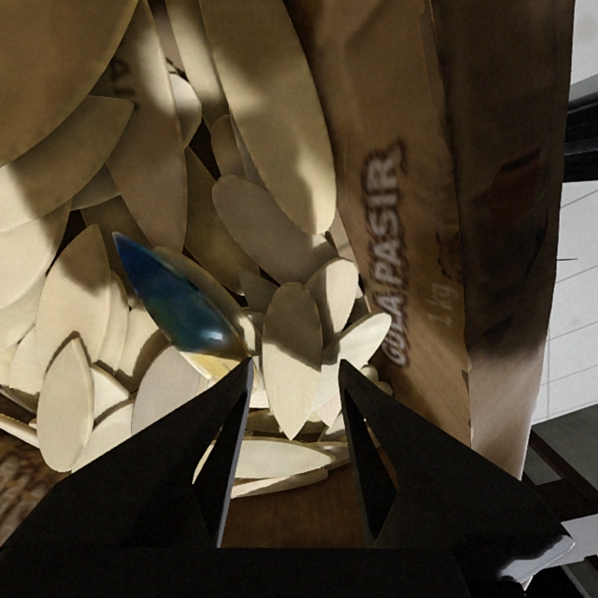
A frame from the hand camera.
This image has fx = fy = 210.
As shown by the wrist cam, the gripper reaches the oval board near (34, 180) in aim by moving up.
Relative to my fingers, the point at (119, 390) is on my left.
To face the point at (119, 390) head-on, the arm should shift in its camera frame down.
